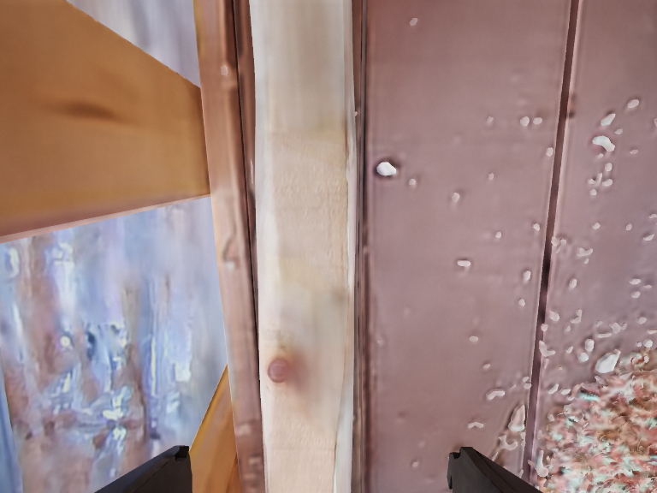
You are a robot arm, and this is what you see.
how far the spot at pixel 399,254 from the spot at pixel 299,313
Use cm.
Approx. 5.6 centimetres.
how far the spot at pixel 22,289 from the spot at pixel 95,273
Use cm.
Approx. 13.0 centimetres.
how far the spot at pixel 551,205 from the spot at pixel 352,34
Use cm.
Approx. 12.6 centimetres.
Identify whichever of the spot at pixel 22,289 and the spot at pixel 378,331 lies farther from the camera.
The spot at pixel 22,289.
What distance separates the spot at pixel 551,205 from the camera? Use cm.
Approx. 17.3 centimetres.
